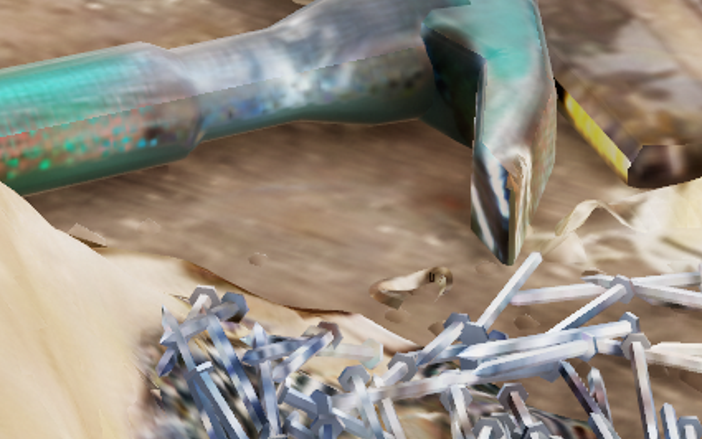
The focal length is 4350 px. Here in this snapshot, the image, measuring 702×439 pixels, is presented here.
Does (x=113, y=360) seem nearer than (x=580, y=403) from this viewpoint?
Yes

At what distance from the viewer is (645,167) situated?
68.0 centimetres

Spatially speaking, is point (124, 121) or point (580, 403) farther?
point (124, 121)

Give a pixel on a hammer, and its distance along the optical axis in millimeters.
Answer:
(464, 40), 687 millimeters

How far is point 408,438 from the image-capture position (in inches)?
23.57

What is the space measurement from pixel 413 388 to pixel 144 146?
89 millimetres

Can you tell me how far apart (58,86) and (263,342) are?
91 millimetres

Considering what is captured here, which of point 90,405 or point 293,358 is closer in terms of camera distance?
point 90,405

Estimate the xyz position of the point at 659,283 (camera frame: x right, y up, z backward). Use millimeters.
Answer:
(46, -9, -649)

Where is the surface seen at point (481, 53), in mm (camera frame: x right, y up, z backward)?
(21, 26, -685)

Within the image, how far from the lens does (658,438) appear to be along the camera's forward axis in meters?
0.611

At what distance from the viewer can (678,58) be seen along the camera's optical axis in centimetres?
70.5

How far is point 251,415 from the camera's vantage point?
22.71 inches

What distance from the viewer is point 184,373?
571 millimetres

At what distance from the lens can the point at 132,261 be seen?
24.37 inches

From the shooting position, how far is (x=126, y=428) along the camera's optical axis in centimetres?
55.9

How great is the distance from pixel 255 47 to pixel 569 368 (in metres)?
0.093
